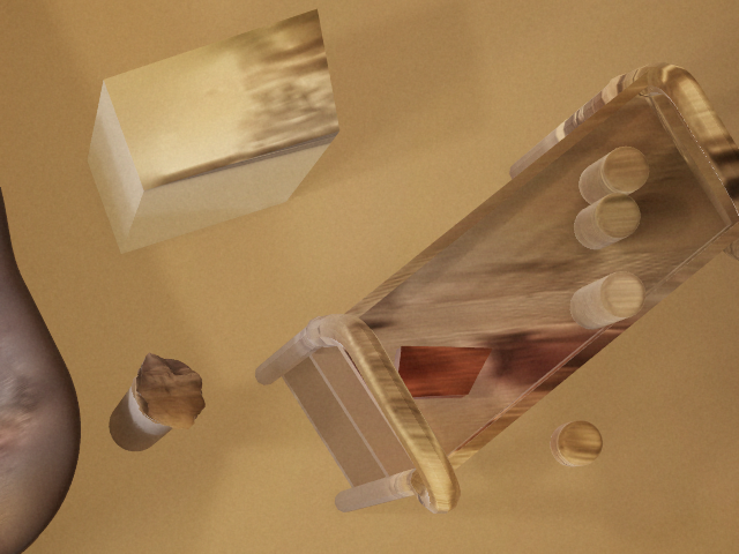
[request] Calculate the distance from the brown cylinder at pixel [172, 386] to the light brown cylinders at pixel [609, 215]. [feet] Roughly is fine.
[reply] about 2 ft
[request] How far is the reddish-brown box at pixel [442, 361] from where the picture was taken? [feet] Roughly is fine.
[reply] about 10 ft
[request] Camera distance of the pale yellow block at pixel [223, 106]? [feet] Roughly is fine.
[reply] about 10 ft
